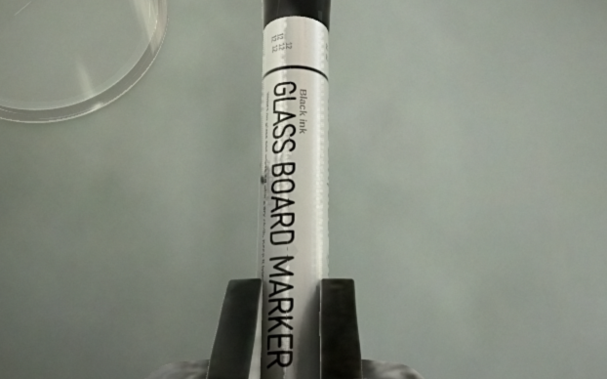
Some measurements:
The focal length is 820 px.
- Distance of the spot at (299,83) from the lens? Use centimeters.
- 18.4 centimeters
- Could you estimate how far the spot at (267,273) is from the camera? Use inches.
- 6.7 inches
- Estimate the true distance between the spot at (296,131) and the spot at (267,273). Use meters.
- 0.032 meters
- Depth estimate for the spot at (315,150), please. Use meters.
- 0.180 meters
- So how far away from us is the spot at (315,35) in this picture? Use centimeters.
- 19.0 centimeters
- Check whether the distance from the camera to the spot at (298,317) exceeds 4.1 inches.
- Yes
